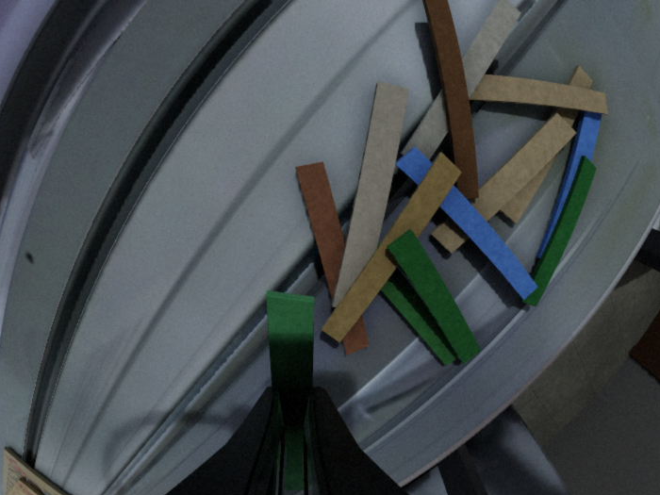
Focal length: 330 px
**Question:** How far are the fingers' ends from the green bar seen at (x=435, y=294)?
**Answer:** 0.071 meters

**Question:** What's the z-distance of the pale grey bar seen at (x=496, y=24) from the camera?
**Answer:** 0.089 meters

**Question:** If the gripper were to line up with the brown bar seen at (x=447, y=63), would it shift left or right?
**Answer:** Right

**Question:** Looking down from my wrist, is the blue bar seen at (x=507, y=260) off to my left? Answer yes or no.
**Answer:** No

